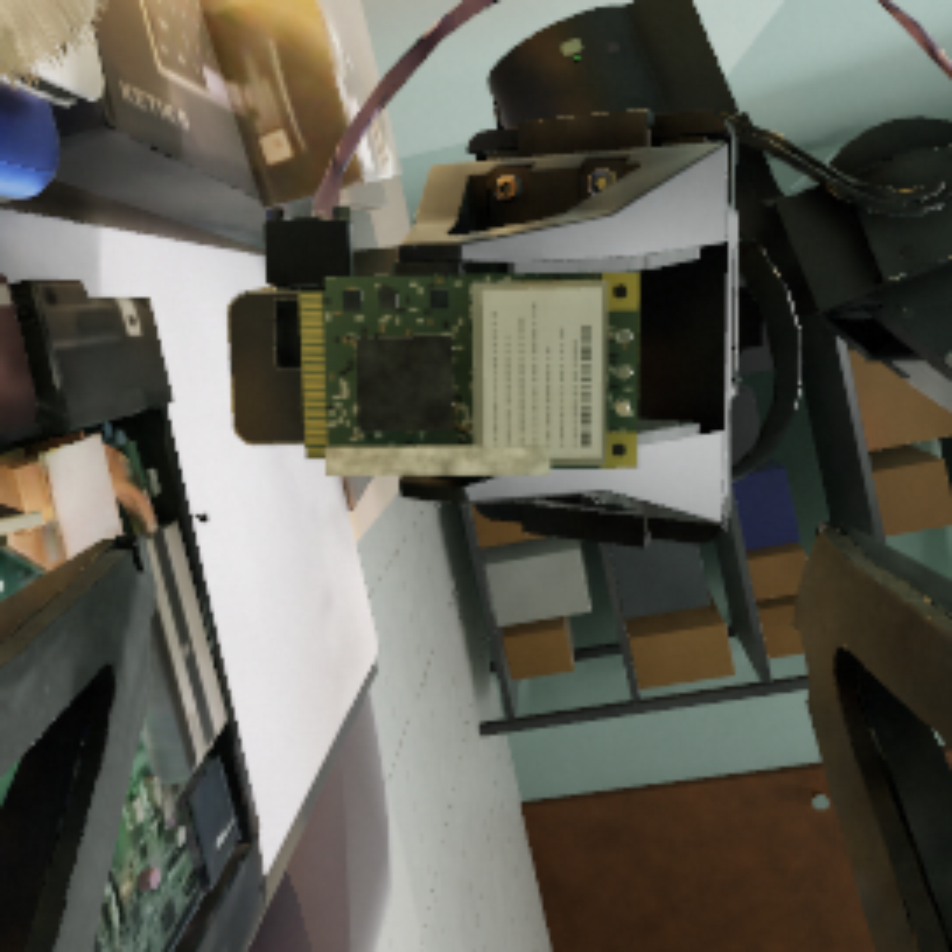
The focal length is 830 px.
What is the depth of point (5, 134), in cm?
23.8
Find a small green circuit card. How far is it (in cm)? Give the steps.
Position in the image: (435, 348)
Edges: (301, 374), (637, 374)
Size in the image = 637 − 301 = 336 px
Actual size ≈ 5.0 cm
Distance = focal length × actual size ÷ size in the image = 830 × 5.0 ÷ 336 = 12.4 cm
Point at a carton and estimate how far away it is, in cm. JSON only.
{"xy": [257, 40], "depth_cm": 39.5}
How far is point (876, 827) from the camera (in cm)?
8.0
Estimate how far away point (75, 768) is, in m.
0.08
